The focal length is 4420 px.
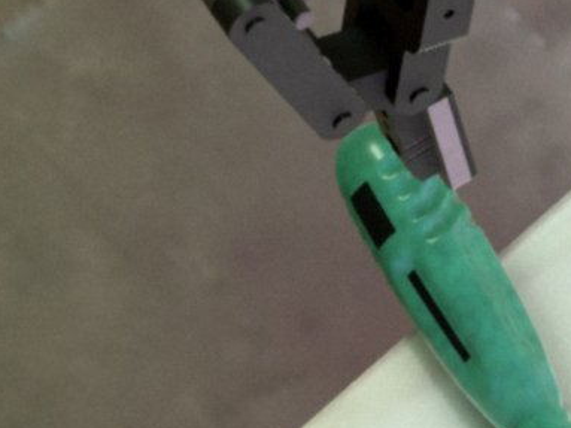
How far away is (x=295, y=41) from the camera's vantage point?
36.11 inches

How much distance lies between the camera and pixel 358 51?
37.49 inches

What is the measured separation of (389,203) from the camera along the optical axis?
43.33 inches

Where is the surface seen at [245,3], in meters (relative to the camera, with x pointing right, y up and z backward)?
(-0.008, 0.043, -0.902)

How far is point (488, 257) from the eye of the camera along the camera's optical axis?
3.609ft

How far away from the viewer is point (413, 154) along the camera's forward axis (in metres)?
0.978

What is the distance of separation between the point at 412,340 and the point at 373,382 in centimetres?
1.5

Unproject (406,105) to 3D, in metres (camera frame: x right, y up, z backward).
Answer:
(0.026, 0.023, -0.954)

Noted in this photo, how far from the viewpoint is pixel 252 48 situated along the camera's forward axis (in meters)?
0.912

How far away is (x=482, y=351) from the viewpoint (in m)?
1.085

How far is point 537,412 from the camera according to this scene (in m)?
1.082
